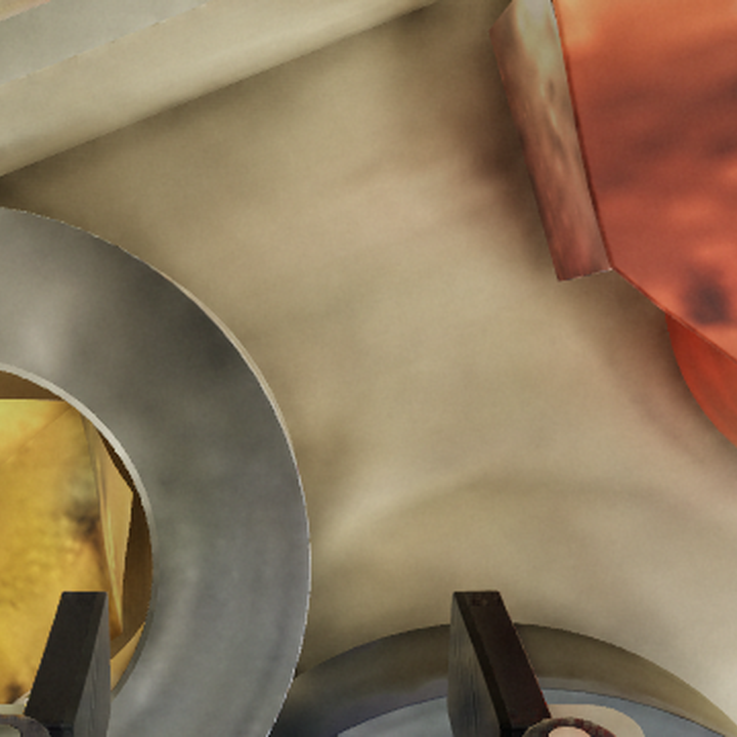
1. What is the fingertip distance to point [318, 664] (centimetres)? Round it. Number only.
9
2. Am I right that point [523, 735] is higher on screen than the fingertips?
no
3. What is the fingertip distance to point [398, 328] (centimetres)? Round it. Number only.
10
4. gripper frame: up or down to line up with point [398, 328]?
up
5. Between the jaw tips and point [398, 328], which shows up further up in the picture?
point [398, 328]
